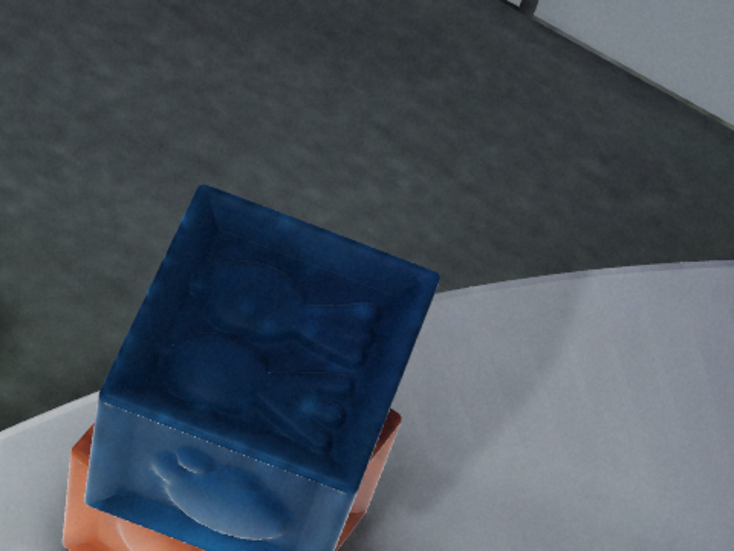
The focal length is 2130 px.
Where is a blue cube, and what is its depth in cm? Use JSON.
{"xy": [213, 418], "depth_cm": 41.7}
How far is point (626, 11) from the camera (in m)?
1.50
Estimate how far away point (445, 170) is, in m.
1.47
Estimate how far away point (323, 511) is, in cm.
42.9
